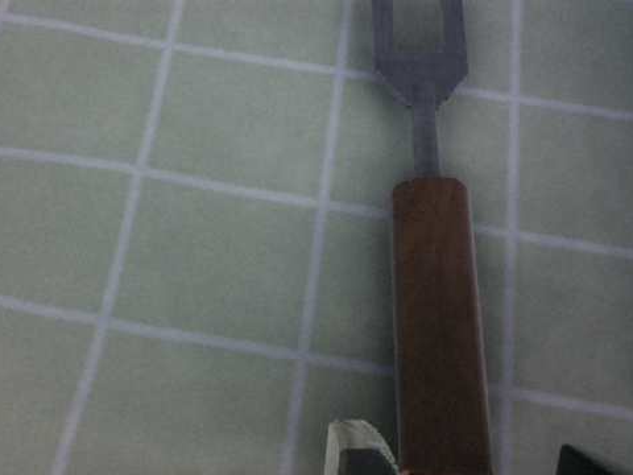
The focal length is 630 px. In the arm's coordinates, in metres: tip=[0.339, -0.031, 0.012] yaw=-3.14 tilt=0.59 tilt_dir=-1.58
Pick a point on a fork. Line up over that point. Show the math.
Fork: at (423, 288)
Going straight down, the gripper lands at: (445, 463)
Error right in the picture ≈ -0.001 m
Error up in the picture ≈ 0.035 m
Picture right, in the arm's axes = (cos(yaw), sin(yaw)) = (cos(-3.14), sin(-3.14)) = (-1.000, -0.002)
Picture up, in the arm's axes = (-sin(yaw), cos(yaw)) = (0.002, -1.000)
Move = error right * picture right + error up * picture up = -0.001 * (-1.000, -0.002) + 0.035 * (0.002, -1.000) = (0.001, -0.035) m
New position = tip + move = (0.339, -0.031) + (0.001, -0.035) = (0.340, -0.066) m
Length of the move = sqrt(0.001^2 + (-0.035)^2) = 0.035 m
Lined up before the move (within 0.02 m)? 0.035 >= 0.02, so no
